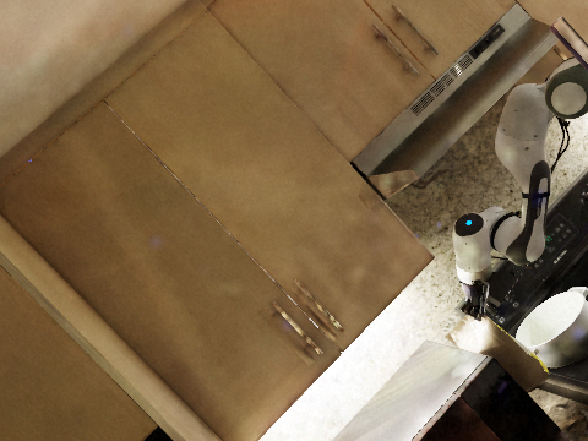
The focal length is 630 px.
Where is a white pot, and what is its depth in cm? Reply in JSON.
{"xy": [566, 311], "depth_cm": 204.8}
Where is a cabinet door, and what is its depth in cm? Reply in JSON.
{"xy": [131, 199], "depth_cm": 172.8}
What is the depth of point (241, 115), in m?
1.801
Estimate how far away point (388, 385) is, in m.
2.031
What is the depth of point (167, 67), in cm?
177.3
